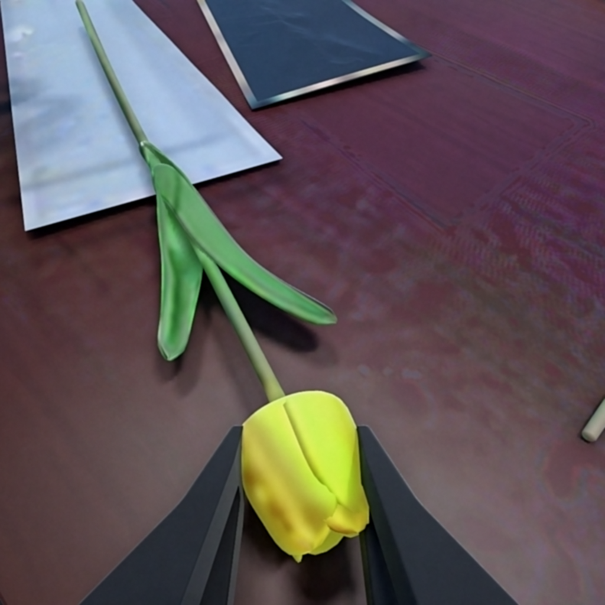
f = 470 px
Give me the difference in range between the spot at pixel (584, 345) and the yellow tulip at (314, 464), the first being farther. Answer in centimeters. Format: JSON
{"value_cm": 6.9}
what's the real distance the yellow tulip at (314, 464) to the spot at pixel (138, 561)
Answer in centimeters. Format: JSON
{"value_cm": 4.6}
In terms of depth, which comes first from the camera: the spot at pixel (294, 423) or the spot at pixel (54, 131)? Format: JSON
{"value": "spot at pixel (294, 423)"}
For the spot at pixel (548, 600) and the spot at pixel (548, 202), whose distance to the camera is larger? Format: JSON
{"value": "spot at pixel (548, 202)"}
